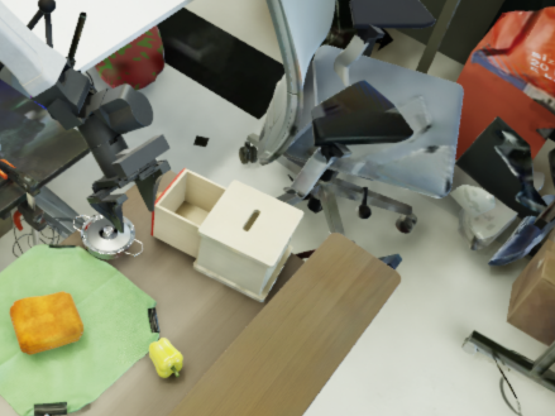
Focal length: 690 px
[INFO] direct distance the yellow bell pepper at pixel (164, 366)–the orange block at pixel (48, 333): 194 millimeters.
[INFO] the wooden chest at pixel (244, 257) camera range: 1219 millimeters.
[INFO] closer one (pixel (276, 252), pixel (395, 333)): Pixel (276, 252).
[INFO] direct distance pixel (139, 161)–the wooden chest at pixel (244, 257): 280 millimeters.
[INFO] depth at the orange block at pixel (48, 333): 1099 millimeters.
[INFO] camera depth of the yellow bell pepper at pixel (164, 366): 1115 millimeters.
